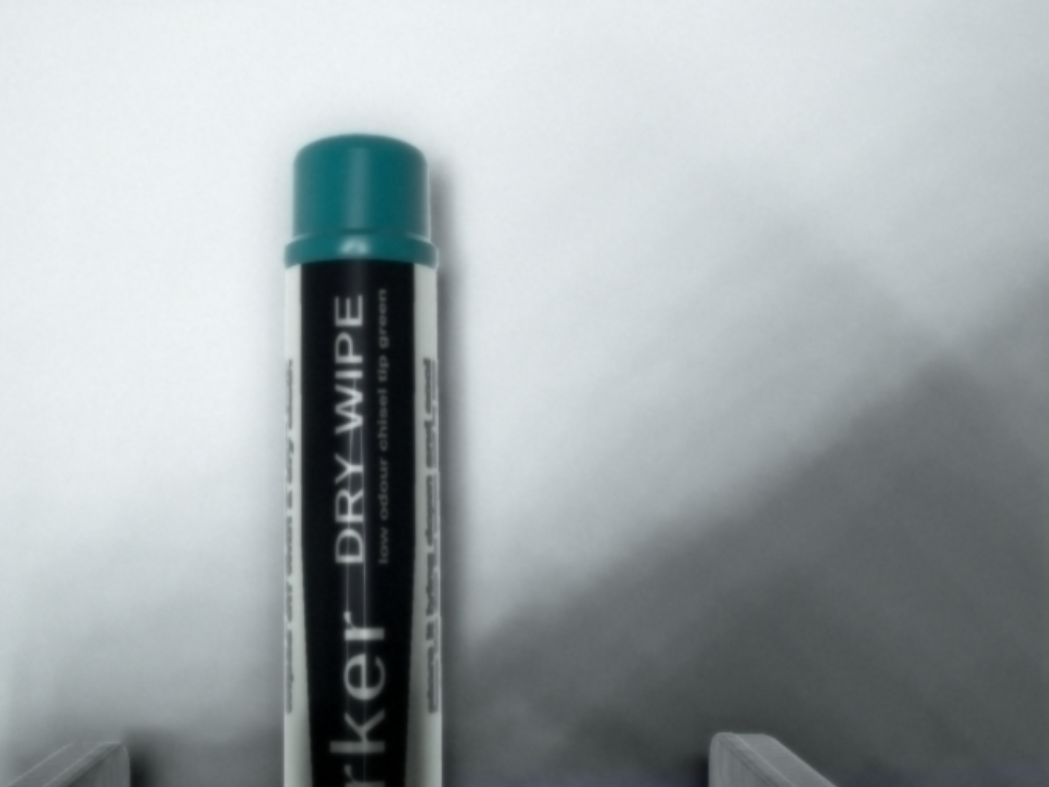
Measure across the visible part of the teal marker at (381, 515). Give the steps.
Real span ≈ 1.6 cm
Endpoints: (284, 516), (440, 515)
Span in the image = √((440 − 284)² + (516 − 515)²) = 156 px
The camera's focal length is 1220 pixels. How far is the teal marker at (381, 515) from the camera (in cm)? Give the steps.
Depth = focal length × real span ÷ span in the image = 1220 × 1.6 ÷ 156 = 12.5 cm
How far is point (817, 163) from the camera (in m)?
0.135
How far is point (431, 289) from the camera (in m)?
0.124
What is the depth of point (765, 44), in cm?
13.6
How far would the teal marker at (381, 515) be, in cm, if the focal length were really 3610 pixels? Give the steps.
Depth = focal length × real span ÷ span in the image = 3610 × 1.6 ÷ 156 = 37.0 cm
